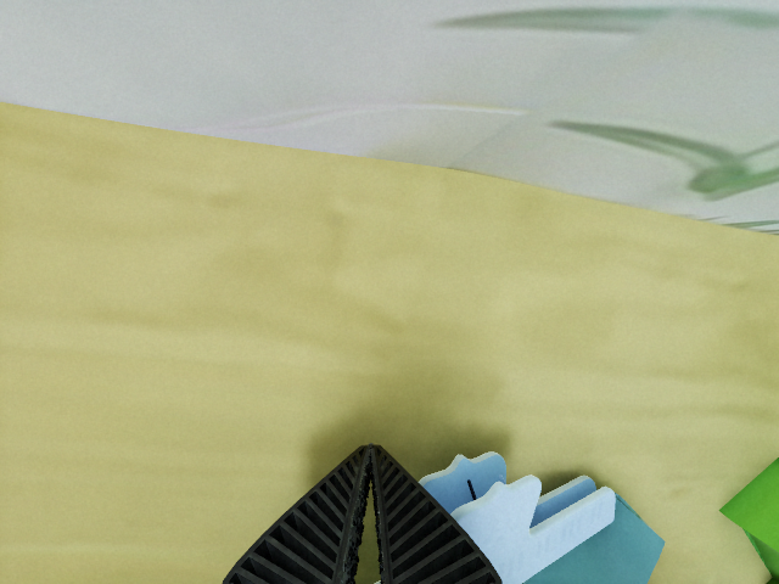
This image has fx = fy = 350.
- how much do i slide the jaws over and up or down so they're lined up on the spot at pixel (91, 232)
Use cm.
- 9.5 centimeters to the left, then 6.4 centimeters up
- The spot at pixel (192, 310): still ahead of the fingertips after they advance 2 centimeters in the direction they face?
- Yes
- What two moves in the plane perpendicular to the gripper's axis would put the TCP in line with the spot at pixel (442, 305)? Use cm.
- 2.8 centimeters to the right, then 2.8 centimeters up
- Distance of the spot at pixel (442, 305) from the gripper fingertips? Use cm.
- About 6.2 centimeters
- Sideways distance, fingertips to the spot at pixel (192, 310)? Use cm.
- 6.6 centimeters to the left
